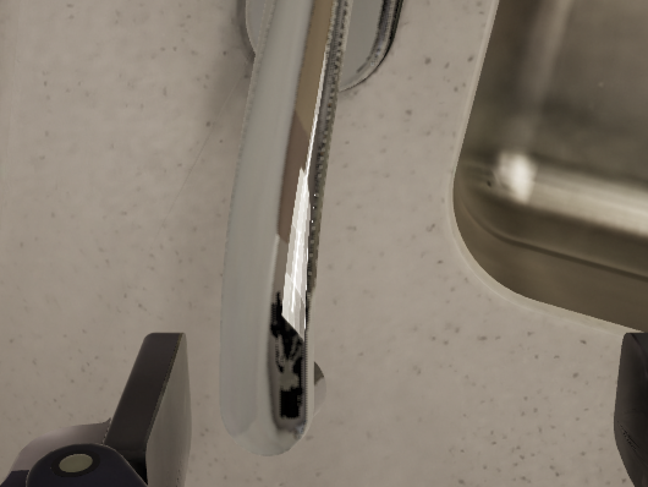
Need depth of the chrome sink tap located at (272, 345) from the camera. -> ~23.8 cm
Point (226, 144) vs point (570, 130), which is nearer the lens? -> point (226, 144)
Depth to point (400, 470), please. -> ~40.5 cm
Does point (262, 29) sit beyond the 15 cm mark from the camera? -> yep
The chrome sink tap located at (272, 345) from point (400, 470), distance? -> ~18.8 cm
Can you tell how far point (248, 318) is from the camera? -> ~23.9 cm
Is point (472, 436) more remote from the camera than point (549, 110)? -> nope
